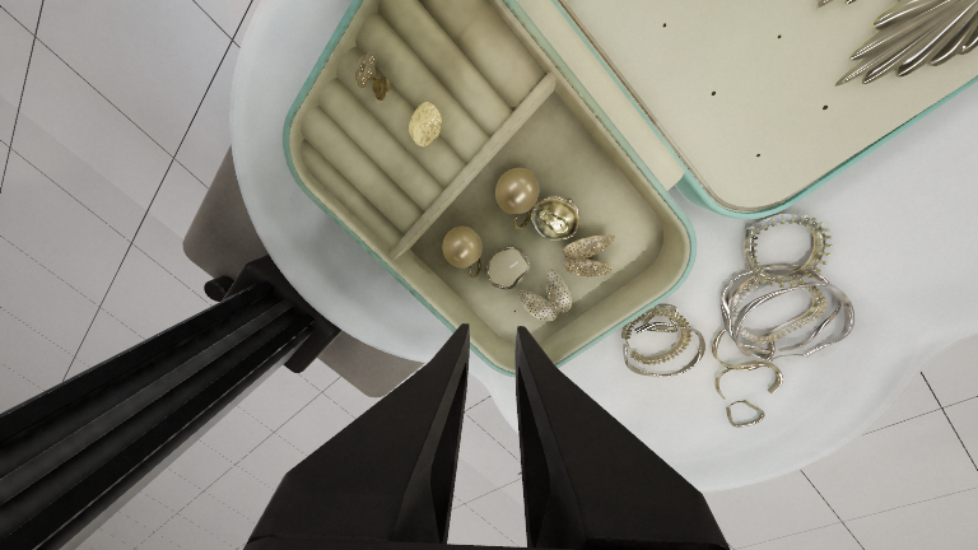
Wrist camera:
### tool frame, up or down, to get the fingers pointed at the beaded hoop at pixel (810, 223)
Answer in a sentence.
In the tool frame, the vertical direction toward the beaded hoop at pixel (810, 223) is up.

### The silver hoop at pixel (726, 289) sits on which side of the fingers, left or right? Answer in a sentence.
Compared with the jaws, the silver hoop at pixel (726, 289) is off to the right.

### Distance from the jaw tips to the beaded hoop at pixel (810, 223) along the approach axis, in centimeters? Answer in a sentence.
Along the gripper's pointing direction, the beaded hoop at pixel (810, 223) lies ahead of the fingertips by 3.6 cm.

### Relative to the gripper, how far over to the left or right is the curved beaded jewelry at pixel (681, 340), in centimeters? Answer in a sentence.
I need to move sideways to line up with the curved beaded jewelry at pixel (681, 340), and the move is 9.9 cm right.

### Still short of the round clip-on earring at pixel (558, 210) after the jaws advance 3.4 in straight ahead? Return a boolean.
False

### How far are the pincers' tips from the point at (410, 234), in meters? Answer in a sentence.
From the end effector fingertips to the point at (410, 234) it is 0.058 m.

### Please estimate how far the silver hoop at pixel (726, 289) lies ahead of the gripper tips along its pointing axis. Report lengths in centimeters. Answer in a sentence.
The approach-axis offset between the TCP and the silver hoop at pixel (726, 289) is 3.5 cm.

